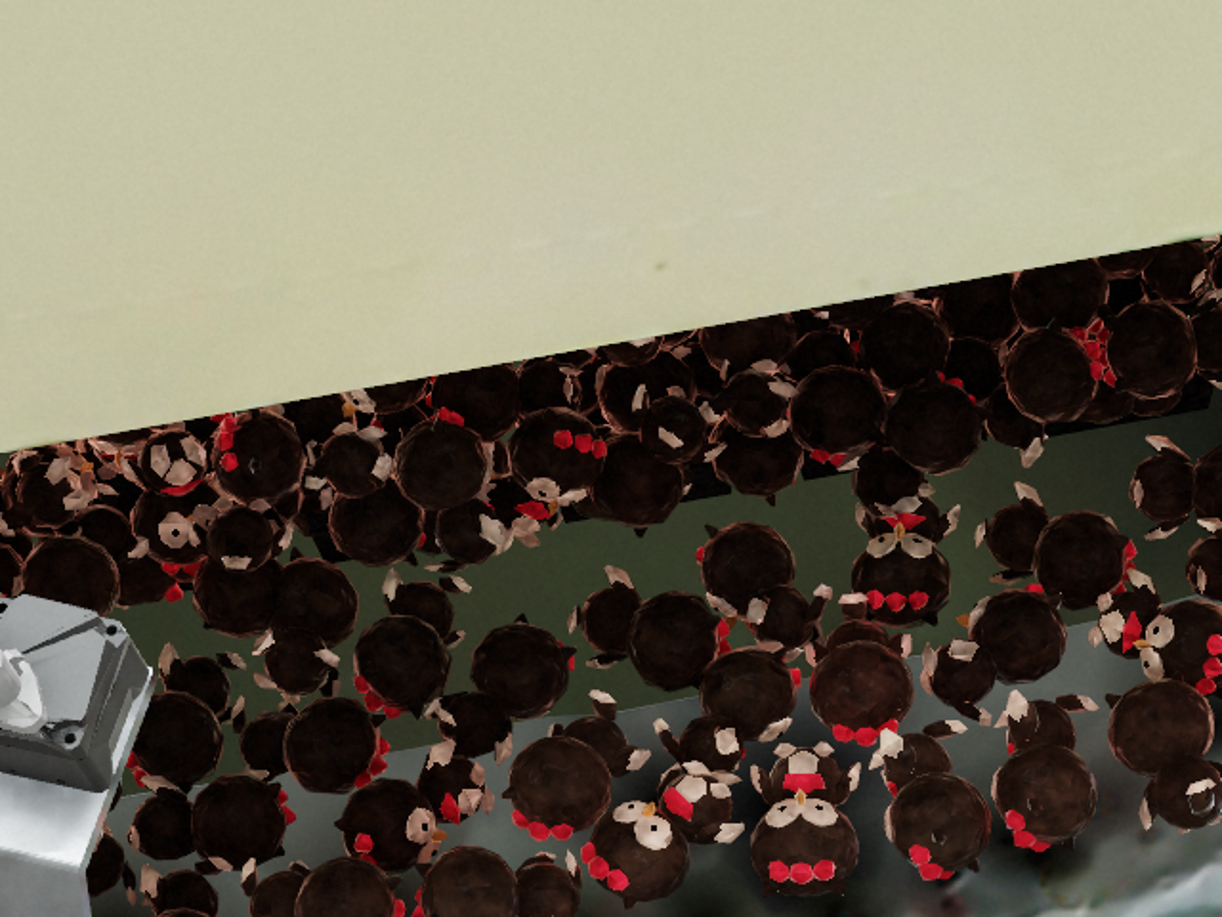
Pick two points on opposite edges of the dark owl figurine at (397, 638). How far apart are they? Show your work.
Real size ~ 2.1 cm
Endpoints: (366, 627), (452, 657)
Size in the image = sqrt((452 - 366)**2 + (657 - 627)**2) = 91 px
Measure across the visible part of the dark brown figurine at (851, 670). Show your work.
Real size ~ 2.2 cm
Endpoints: (811, 673), (908, 666)
Size in the image = sqrt((908 - 811)**2 + (673 - 666)**2) = 97 px
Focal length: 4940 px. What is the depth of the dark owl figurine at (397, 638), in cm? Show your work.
Depth = focal length * real size / size in the image = 4940 * 2.1 / 91 = 114.0 cm
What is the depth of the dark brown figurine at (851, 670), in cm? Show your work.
Depth = focal length * real size / size in the image = 4940 * 2.2 / 97 = 112.0 cm
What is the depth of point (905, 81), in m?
0.918
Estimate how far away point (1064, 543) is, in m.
1.149
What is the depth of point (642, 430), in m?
1.169
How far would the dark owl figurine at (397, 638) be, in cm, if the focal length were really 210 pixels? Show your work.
Depth = focal length * real size / size in the image = 210 * 2.1 / 91 = 4.8 cm
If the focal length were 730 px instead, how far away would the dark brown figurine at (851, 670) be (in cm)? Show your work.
Depth = focal length * real size / size in the image = 730 * 2.2 / 97 = 16.6 cm
